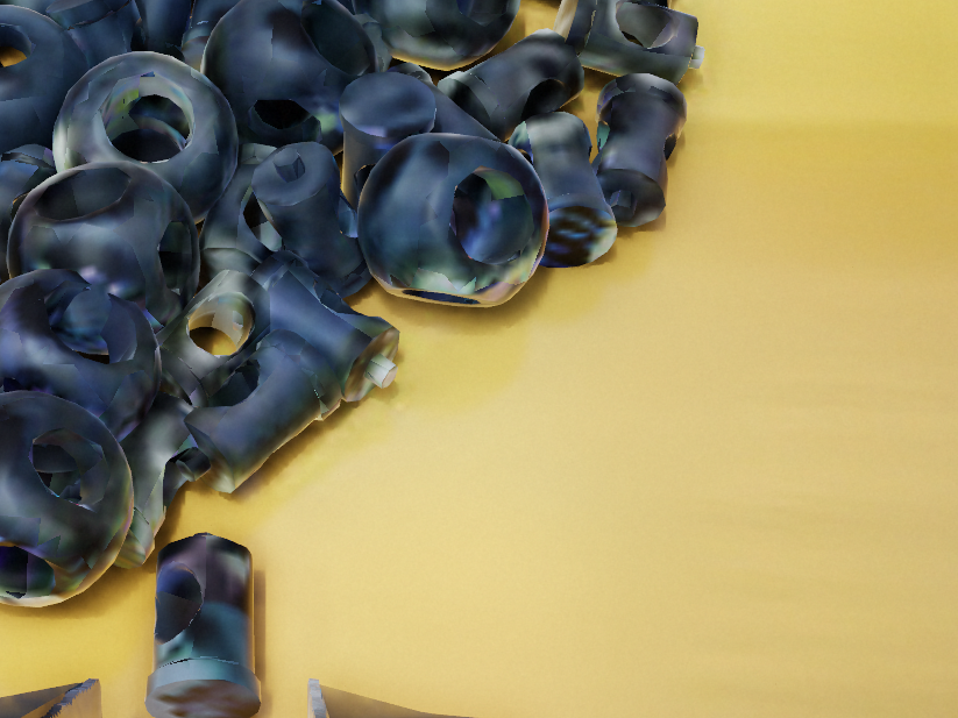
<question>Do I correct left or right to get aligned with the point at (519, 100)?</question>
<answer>Right.</answer>
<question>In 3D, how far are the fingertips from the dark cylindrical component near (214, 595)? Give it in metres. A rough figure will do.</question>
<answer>Roughly 0.01 m.</answer>
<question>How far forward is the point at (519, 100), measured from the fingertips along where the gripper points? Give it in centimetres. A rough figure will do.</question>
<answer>Roughly 5 cm.</answer>
